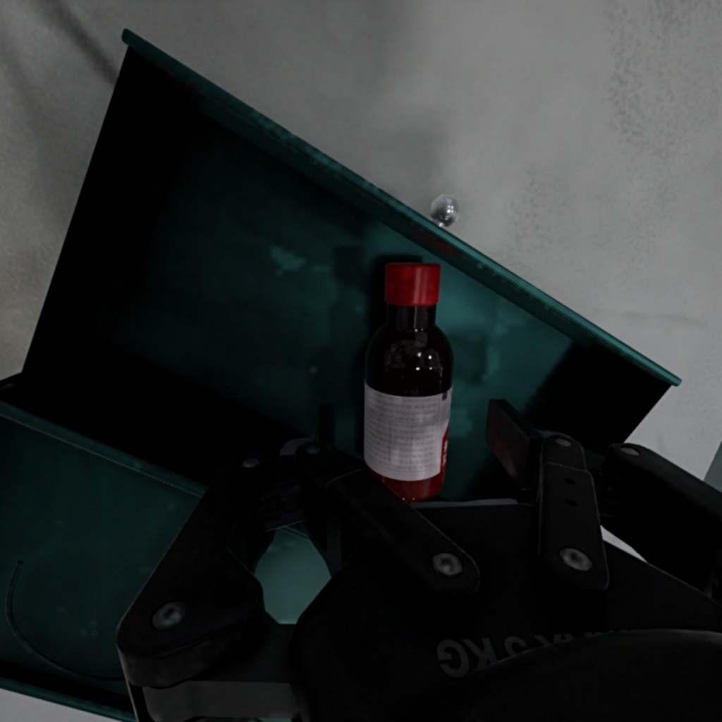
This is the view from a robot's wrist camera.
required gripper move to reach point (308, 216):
Left by 4.6 centimetres; up by 8.9 centimetres; forward by 4.1 centimetres.
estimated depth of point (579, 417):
19.3 centimetres.
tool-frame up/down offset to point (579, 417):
Down by 1.0 centimetres.
